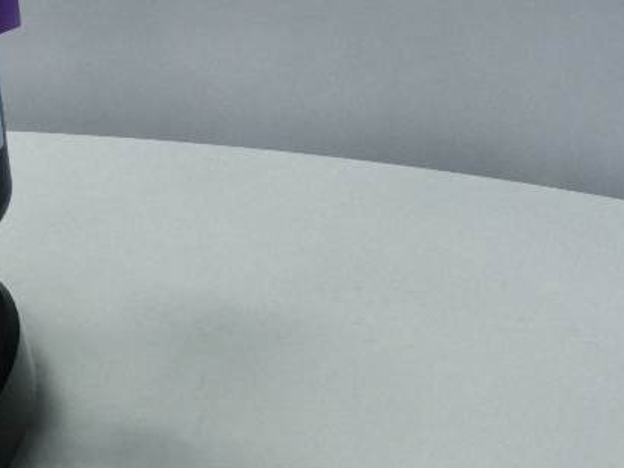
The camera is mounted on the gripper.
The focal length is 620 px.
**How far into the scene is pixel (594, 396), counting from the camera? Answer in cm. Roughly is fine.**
23 centimeters

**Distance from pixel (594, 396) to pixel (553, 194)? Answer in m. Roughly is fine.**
0.20 meters

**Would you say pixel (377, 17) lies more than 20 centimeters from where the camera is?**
yes

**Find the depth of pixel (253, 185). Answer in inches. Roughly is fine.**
16 inches

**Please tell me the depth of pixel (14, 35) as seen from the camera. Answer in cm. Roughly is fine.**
53 centimeters

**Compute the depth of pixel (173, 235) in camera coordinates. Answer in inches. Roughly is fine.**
14 inches

